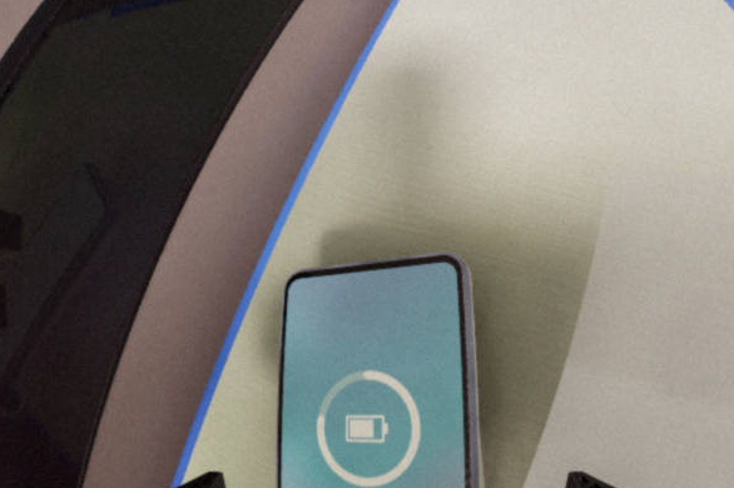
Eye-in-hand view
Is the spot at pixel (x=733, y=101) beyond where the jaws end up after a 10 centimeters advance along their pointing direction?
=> Nope.
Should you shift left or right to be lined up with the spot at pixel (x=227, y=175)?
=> Left.
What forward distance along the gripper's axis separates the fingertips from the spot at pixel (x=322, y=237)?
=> 10.4 centimeters.
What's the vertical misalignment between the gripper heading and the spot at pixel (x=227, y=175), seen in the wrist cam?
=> Up by 10.3 centimeters.
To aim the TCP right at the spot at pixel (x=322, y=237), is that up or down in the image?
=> Up.
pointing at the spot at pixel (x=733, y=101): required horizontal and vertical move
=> Right by 18.6 centimeters, up by 15.0 centimeters.
